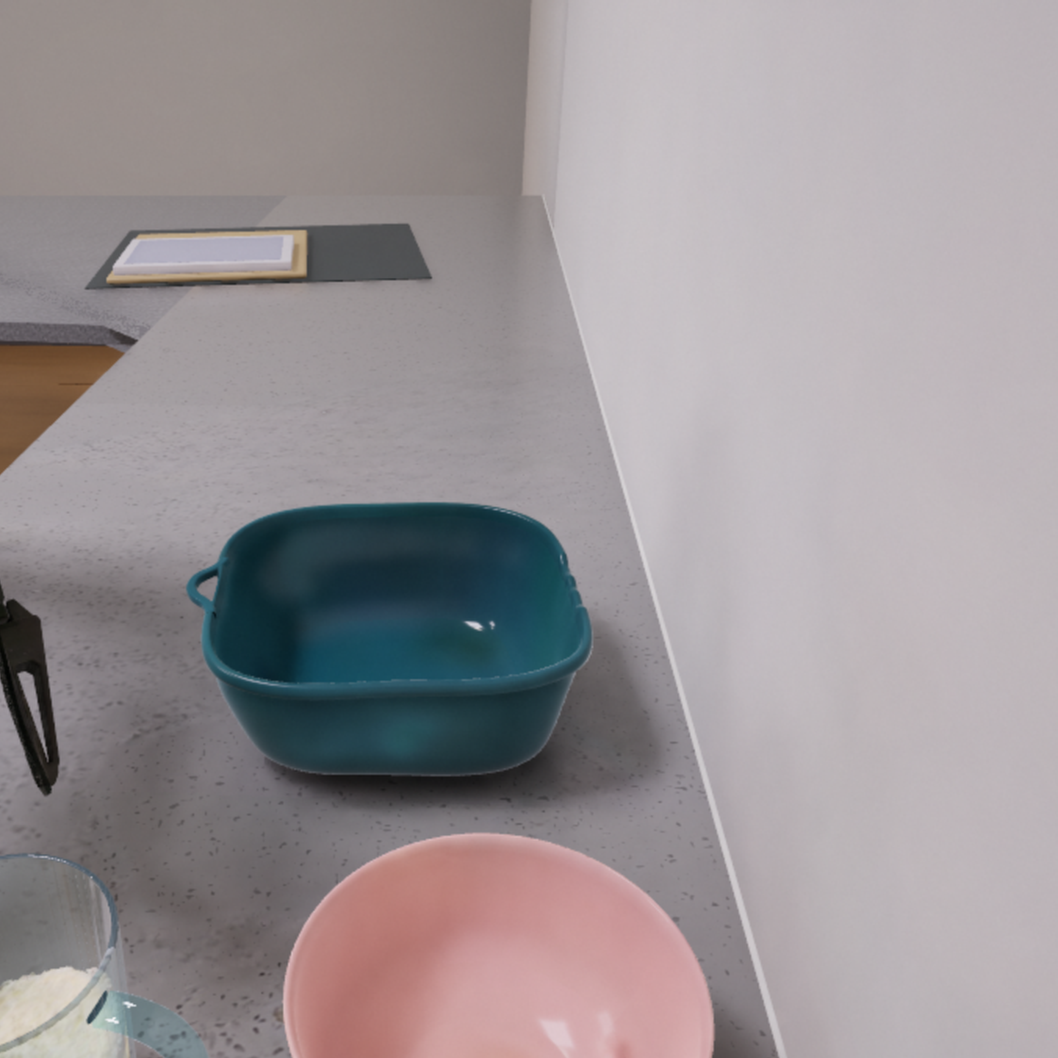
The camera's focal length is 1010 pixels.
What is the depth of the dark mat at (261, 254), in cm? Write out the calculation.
Real size ≈ 52.1 cm
Edge pixels: (106, 259), (420, 250)
Size in the image = √((420 − 106)² + (259 − 250)²) = 314 px
Distance from the camera = focal length × real size / size in the image = 1010 × 52.1 / 314 = 167.6 cm
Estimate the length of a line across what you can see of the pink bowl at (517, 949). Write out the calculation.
Real size ≈ 14.7 cm
Edge pixels: (283, 1018), (713, 1018)
Size in the image = 713 − 283 = 430 px
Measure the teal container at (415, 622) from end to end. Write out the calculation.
Real size ≈ 20.6 cm
Edge pixels: (200, 639), (593, 639)
Size in the image = 593 − 200 = 393 px
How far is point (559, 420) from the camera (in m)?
1.02
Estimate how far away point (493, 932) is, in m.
0.43
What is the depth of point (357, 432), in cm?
99.4
